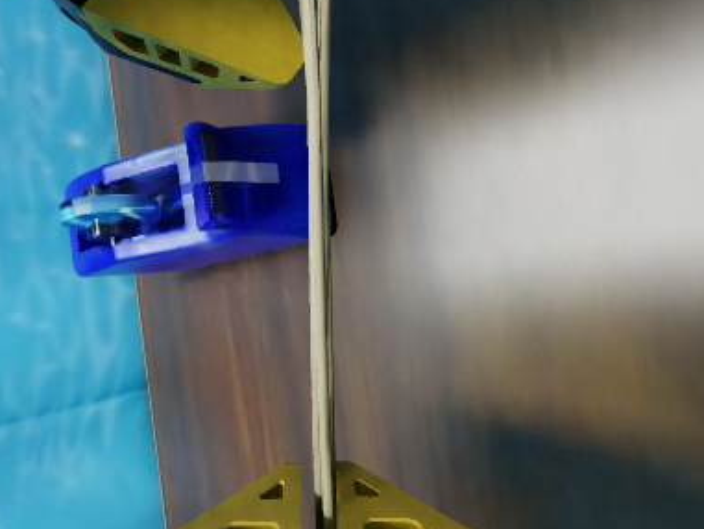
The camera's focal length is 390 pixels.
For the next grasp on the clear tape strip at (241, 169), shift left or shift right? left
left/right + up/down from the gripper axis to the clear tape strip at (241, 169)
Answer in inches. left 1.1 inches; up 2.2 inches
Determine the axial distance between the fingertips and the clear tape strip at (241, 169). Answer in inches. 3.4 inches
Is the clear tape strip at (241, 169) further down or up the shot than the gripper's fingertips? up
